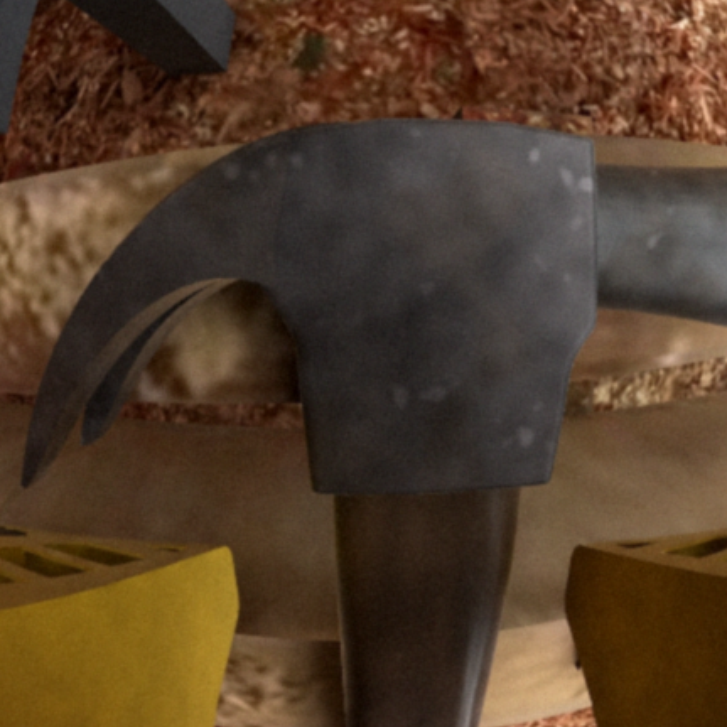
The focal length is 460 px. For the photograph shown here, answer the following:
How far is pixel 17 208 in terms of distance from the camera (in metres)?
0.071

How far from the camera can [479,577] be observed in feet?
0.195

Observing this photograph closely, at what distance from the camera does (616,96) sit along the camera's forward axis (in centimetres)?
22.5

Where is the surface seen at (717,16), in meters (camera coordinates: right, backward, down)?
(0.274, -0.196, -0.250)

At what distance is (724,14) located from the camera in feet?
0.640

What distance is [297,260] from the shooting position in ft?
0.158

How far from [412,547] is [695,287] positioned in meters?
0.052

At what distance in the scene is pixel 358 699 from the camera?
6.9 cm

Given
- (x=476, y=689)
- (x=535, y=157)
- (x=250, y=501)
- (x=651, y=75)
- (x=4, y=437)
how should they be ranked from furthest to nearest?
(x=651, y=75) > (x=4, y=437) > (x=250, y=501) > (x=476, y=689) > (x=535, y=157)

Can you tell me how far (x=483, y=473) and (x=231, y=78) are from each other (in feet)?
0.922

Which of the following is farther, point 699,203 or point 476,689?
point 476,689

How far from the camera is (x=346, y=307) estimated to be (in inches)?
1.94

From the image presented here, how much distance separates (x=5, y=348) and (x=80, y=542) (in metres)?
0.054

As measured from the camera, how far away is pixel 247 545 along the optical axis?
0.130m

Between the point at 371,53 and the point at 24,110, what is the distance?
274 mm

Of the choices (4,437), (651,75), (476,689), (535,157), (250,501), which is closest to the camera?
(535,157)

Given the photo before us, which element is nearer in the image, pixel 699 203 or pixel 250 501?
pixel 699 203

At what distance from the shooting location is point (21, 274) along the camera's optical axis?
0.074 meters

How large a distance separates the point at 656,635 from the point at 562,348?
0.037 m

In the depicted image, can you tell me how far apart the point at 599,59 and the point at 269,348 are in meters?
0.291

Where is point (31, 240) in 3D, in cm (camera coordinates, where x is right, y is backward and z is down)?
(-6.7, -7.2, -2.1)

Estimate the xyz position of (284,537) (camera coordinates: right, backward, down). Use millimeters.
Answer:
(-25, -135, 55)

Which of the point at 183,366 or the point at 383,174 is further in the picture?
the point at 183,366
